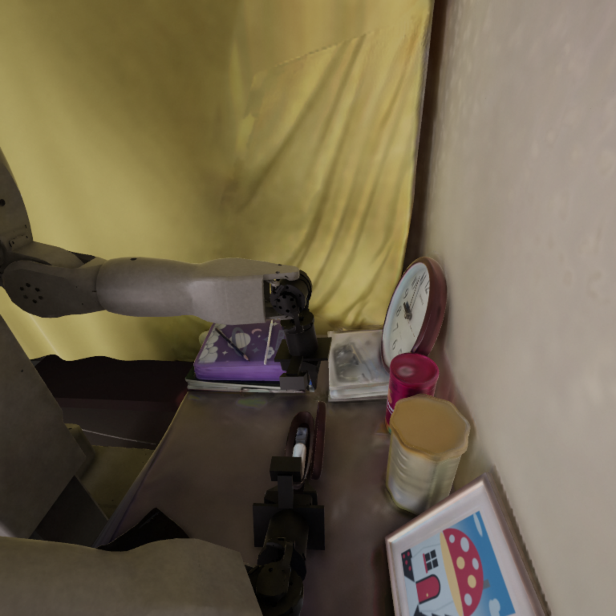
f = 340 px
Report the depth value at the point at [277, 596].
Options: 0.533 m | 0.818 m | 0.348 m
0.348 m
The point at [536, 596] and the white rectangular slab at [339, 392]: which is further from the camera?
Options: the point at [536, 596] | the white rectangular slab at [339, 392]
the white rectangular slab at [339, 392]
Tell me the distance from the viewpoint to the round wall clock at [407, 313].
Options: 0.365 m | 0.737 m | 1.486 m | 2.997 m
0.737 m
Tell me the distance from the viewpoint to the point at [462, 607].
Options: 0.171 m | 0.793 m | 0.368 m | 1.706 m
0.368 m
Would the point at [287, 445] be farther from the viewpoint than the point at [369, 536]?
Options: Yes | No
Yes
